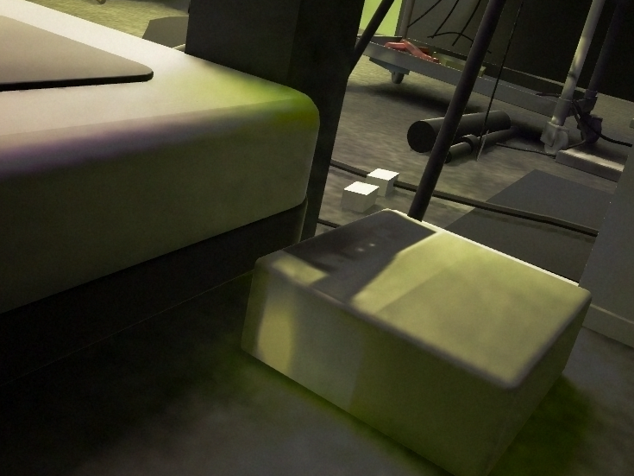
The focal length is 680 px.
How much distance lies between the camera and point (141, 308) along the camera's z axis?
1.764ft

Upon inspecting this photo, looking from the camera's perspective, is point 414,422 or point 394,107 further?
point 394,107

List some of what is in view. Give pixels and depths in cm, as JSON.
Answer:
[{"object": "cart", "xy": [551, 95], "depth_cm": 181.1}]

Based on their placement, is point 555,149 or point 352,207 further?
point 555,149

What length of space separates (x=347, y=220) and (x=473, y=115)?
75.3 cm

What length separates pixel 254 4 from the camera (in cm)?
71.4

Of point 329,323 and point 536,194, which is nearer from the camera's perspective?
point 329,323

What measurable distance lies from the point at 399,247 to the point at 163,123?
0.29 m

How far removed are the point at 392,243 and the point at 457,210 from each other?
1.638 feet

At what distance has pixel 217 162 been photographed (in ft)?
1.83

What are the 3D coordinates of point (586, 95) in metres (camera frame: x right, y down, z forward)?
(0.779, -0.411, 1.974)

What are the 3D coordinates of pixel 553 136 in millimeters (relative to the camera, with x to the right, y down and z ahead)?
(583, -251, 1687)

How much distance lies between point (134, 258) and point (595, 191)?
4.006 feet

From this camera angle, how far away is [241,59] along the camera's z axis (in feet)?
2.42

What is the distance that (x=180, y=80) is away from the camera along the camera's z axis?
0.64 m

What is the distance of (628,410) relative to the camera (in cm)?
69.5

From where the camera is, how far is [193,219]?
559 mm

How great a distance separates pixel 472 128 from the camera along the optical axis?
63.01 inches
